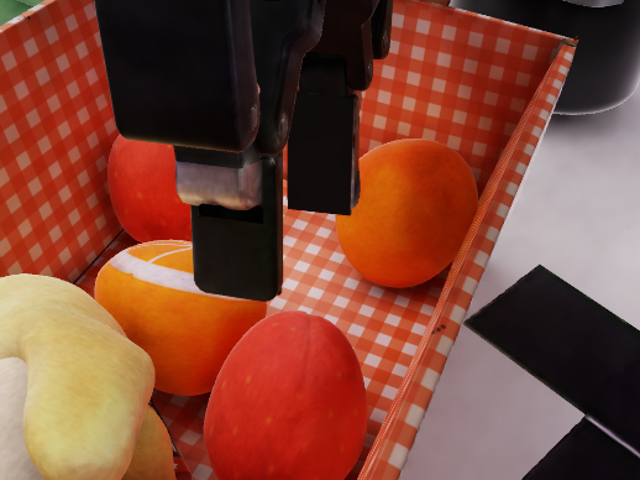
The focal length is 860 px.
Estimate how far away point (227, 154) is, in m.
0.186
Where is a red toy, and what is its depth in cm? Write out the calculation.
Location: (258, 444)
Edge pixels: (207, 407), (367, 407)
Apparent size = 367 - 207 = 160 px
True size ≈ 4.7 cm
Distance = focal length * true size / apparent size = 860 * 4.7 / 160 = 25.3 cm
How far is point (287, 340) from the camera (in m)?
0.246
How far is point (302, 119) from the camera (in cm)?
26.3
